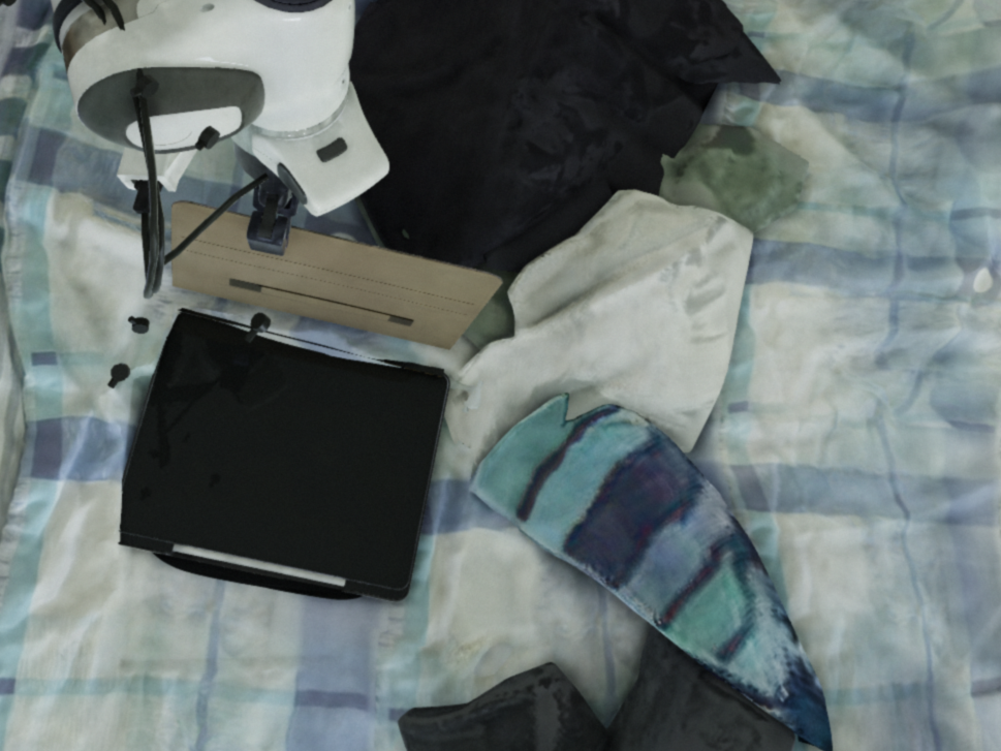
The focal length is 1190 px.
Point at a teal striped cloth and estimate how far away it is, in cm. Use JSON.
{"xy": [592, 487], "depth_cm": 115.5}
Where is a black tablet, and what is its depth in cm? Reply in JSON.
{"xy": [306, 493], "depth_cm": 113.7}
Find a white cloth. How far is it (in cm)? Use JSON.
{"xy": [624, 331], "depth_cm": 116.5}
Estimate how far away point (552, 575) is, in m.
1.150
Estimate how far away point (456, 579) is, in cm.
114.1
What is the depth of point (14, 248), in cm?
114.8
